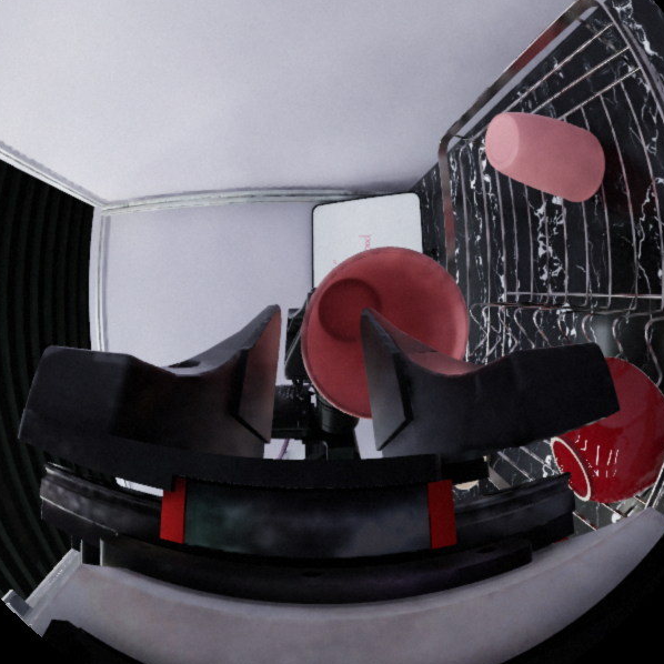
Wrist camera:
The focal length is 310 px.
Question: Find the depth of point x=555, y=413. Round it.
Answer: approximately 3 cm

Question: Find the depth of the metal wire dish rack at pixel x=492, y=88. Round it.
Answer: approximately 20 cm

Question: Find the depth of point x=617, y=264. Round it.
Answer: approximately 20 cm

